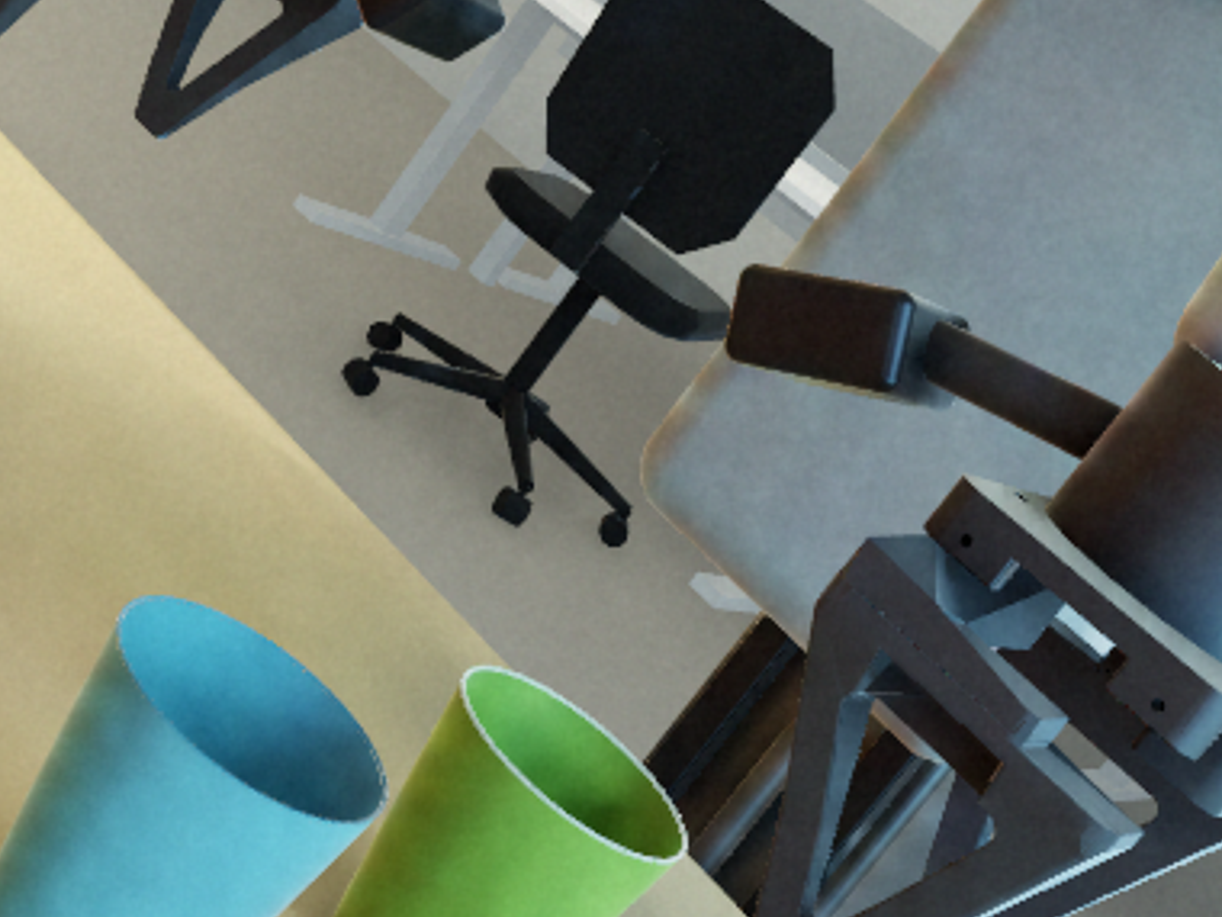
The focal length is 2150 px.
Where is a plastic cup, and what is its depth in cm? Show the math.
Position in the image: (204, 789)
Opposite edges: (52, 745), (318, 878)
Span in pixels = sqrt((318 - 52)^2 + (878 - 745)^2) = 297 px
True span: about 7.0 cm
Distance = focal length * true span / span in pixels = 2150 * 7.0 / 297 = 50.7 cm
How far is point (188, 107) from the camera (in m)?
0.678
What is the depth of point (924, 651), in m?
0.397
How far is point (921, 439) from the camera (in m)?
0.759
